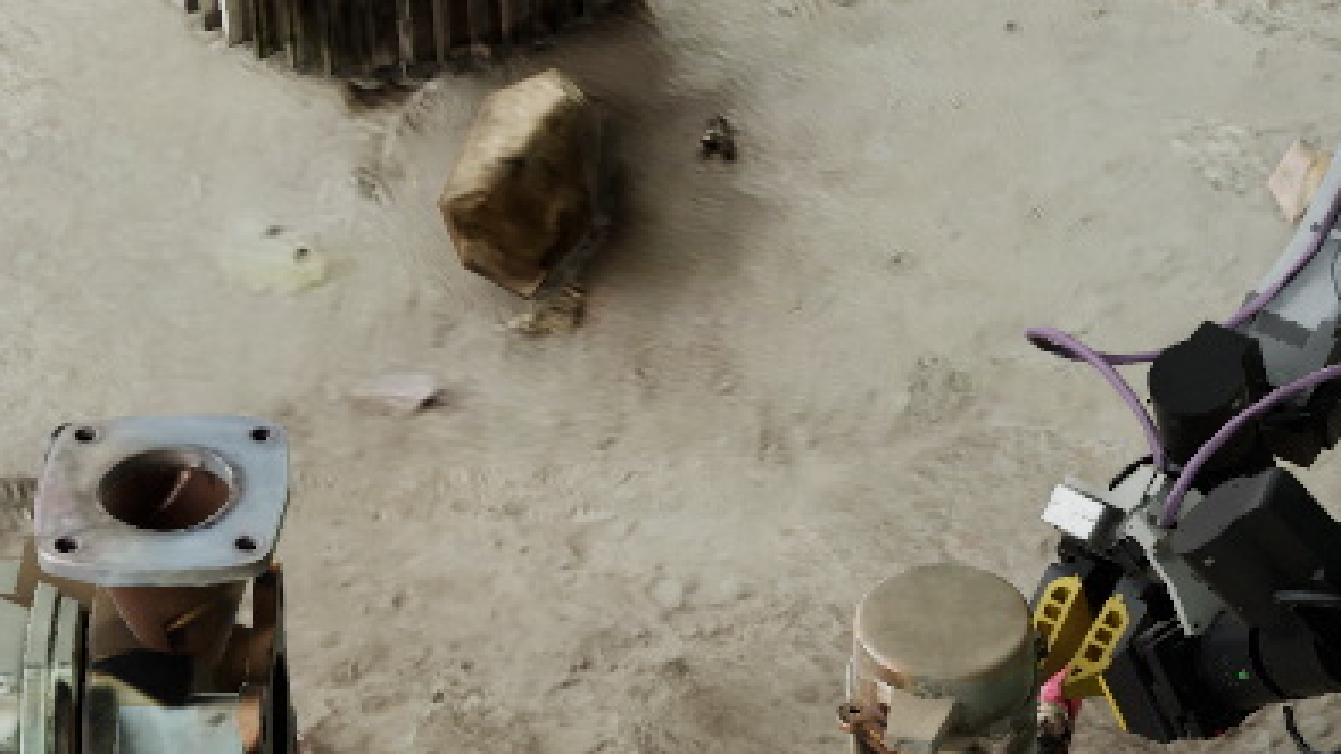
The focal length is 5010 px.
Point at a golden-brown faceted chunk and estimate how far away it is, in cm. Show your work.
Pixel: (530, 199)
Opposite edges: (460, 147), (593, 208)
Size in pixels = √((593 - 460)² + (208 - 147)²) = 146 px
Physical size ≈ 10.8 cm
Depth = focal length × physical size / size in pixels = 5010 × 10.8 / 146 = 370.6 cm
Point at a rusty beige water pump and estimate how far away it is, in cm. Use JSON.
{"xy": [940, 677], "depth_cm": 284.9}
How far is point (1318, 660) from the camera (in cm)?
265.8
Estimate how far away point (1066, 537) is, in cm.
300.7
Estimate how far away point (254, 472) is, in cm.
296.2
